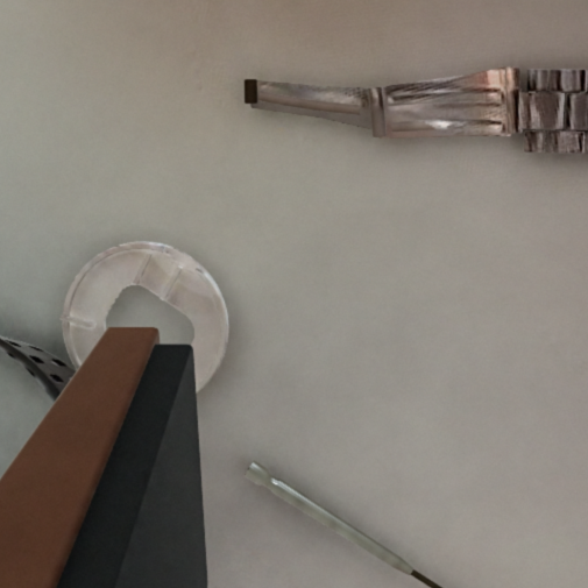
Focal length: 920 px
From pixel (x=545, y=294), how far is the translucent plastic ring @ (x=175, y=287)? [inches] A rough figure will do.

approx. 3 in

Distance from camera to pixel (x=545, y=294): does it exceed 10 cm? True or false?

true

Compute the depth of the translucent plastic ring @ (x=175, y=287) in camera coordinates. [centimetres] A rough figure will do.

approx. 22 cm

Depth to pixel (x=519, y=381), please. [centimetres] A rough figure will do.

approx. 21 cm

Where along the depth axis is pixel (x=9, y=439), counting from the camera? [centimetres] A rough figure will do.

approx. 24 cm

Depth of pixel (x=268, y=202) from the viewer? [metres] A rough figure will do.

approx. 0.21 m

